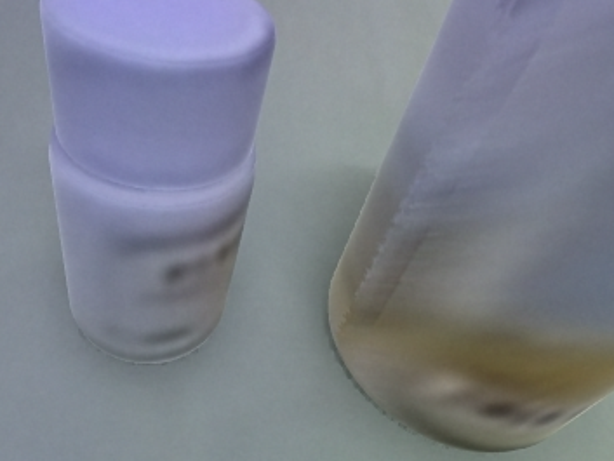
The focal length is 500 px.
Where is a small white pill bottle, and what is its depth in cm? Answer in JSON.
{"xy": [153, 256], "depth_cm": 7.1}
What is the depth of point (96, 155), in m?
0.062
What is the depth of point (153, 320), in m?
0.082
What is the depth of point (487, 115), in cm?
5.9
